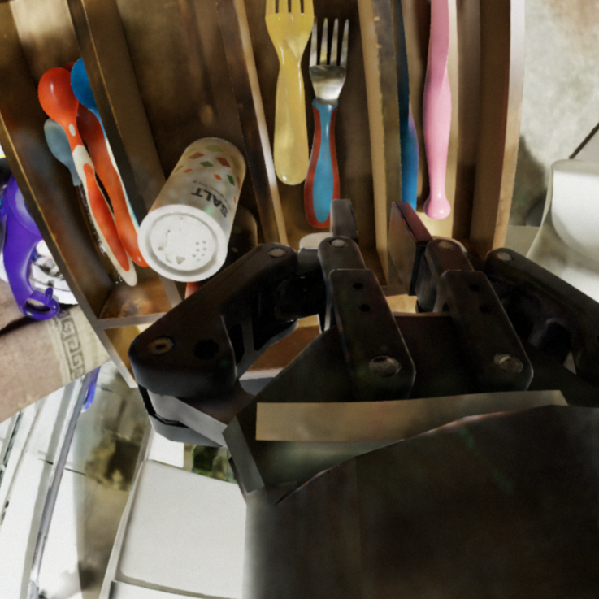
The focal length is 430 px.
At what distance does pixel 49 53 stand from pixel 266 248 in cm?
20.6

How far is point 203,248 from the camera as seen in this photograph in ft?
0.625

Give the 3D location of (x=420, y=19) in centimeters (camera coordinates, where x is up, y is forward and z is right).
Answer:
(15.4, 19.3, 6.6)

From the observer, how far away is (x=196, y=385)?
0.084 metres

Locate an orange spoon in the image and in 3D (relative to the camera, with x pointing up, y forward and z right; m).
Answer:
(56, 82), at (0.121, 0.190, -0.136)

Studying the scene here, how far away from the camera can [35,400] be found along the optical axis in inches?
31.21

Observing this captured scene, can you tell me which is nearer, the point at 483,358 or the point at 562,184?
the point at 483,358

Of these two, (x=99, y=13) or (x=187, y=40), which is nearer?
(x=99, y=13)

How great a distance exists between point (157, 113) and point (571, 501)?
0.852 ft

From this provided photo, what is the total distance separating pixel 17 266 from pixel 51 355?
224 mm

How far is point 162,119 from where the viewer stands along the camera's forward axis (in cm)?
23.1

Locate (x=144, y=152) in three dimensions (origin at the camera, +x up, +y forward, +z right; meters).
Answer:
(0.084, 0.224, -0.089)

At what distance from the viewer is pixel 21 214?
2.024 feet

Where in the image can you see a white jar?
[206, 209]

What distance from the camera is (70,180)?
0.829 feet

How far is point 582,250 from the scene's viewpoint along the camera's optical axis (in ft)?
1.054

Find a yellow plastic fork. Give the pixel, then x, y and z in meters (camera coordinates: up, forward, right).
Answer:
[293, 33], at (0.142, 0.198, -0.003)

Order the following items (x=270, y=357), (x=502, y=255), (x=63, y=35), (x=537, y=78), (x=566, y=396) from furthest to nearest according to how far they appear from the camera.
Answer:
(x=537, y=78), (x=270, y=357), (x=63, y=35), (x=502, y=255), (x=566, y=396)

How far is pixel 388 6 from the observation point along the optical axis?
0.514 feet

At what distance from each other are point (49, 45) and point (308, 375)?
24.8 cm
